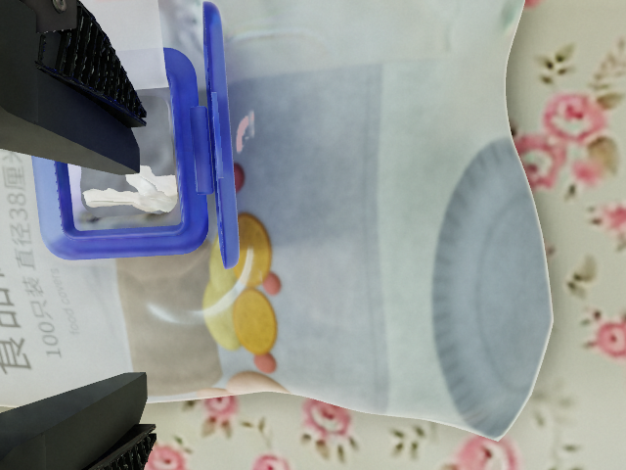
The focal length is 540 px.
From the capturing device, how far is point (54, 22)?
0.432 feet

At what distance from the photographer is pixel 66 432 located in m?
0.129

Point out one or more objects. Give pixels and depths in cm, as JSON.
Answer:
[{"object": "white wipe", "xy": [147, 184], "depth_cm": 19.6}]

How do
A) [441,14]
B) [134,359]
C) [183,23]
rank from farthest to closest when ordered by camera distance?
[134,359] > [183,23] > [441,14]

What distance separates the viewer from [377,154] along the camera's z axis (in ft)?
0.530

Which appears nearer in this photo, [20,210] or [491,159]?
[491,159]

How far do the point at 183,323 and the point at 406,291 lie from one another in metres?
0.081

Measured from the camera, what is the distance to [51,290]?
0.685ft

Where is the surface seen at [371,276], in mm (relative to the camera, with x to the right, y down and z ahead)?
(18, 13, 164)

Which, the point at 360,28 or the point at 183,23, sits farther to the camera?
the point at 183,23

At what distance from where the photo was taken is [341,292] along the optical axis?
166 millimetres

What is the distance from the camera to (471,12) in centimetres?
16.2

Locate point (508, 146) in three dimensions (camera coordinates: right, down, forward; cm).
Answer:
(6.6, -3.0, 18.2)

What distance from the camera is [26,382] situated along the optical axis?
22.6cm

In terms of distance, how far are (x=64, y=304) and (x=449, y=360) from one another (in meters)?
0.148

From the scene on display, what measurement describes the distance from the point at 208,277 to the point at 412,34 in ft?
0.346

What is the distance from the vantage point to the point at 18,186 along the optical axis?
0.199 m

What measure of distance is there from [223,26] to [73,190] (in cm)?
8.1
